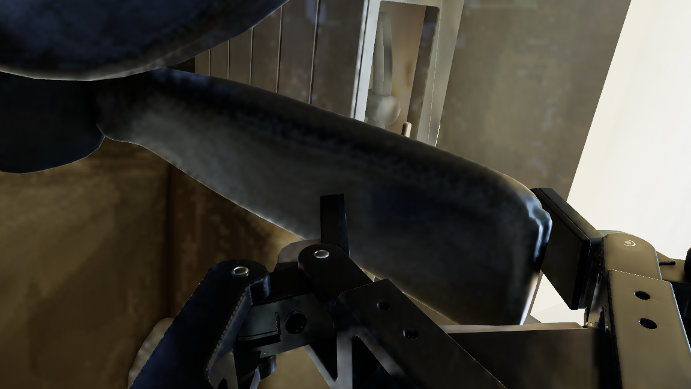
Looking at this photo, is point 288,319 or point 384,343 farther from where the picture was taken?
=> point 288,319
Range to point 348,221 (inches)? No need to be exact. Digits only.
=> 7
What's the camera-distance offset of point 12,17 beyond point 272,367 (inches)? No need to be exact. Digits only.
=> 2
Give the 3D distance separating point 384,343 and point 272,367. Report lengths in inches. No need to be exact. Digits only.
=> 2
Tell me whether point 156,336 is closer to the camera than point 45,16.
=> No
